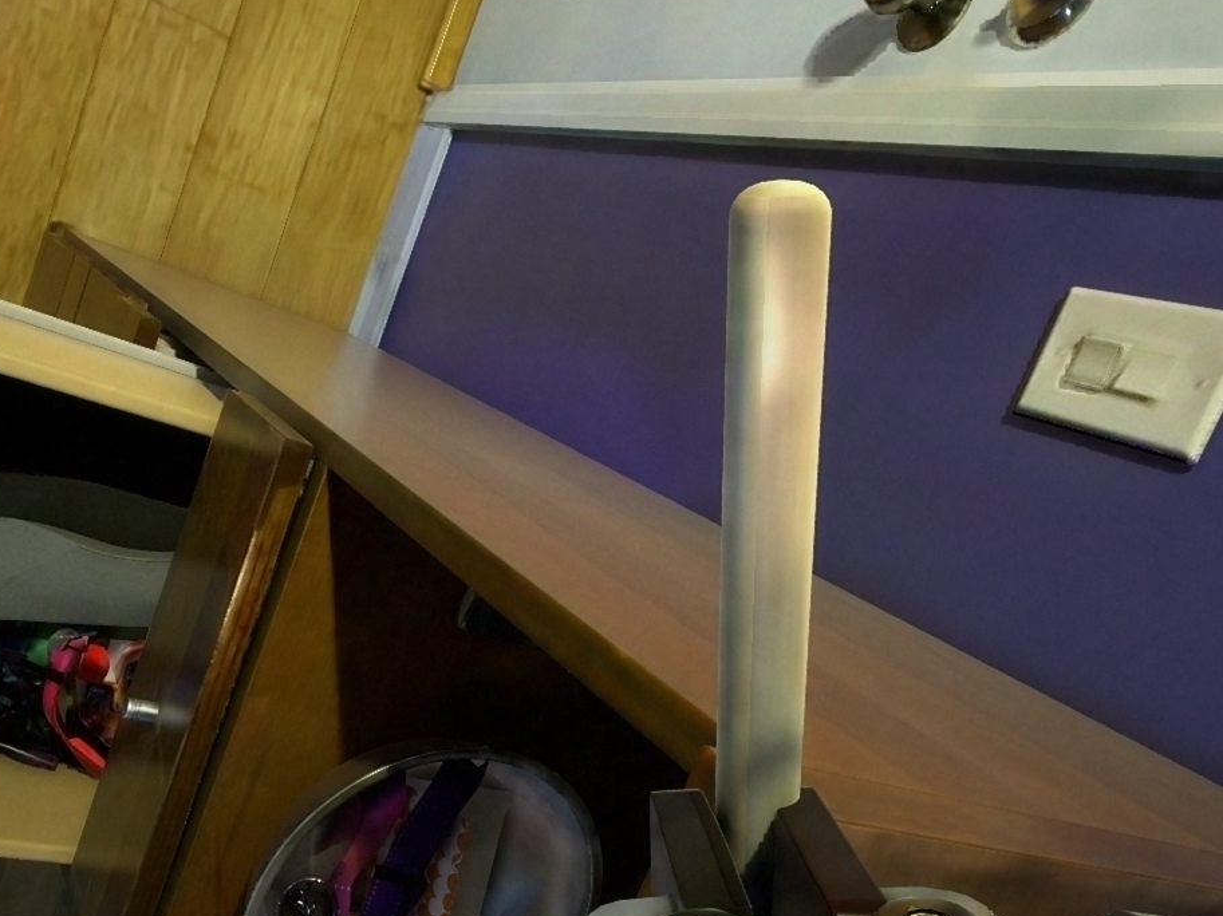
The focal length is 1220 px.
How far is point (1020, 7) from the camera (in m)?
0.810
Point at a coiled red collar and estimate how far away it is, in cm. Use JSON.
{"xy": [70, 652], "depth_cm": 82.4}
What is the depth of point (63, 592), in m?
0.794
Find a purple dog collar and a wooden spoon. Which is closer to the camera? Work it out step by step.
Purple dog collar: at (433, 808), depth: about 62.5 cm
Wooden spoon: at (756, 465), depth: about 14.2 cm
Comparison: 14.2 < 62.5
Closer: wooden spoon
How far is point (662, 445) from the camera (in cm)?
106.7
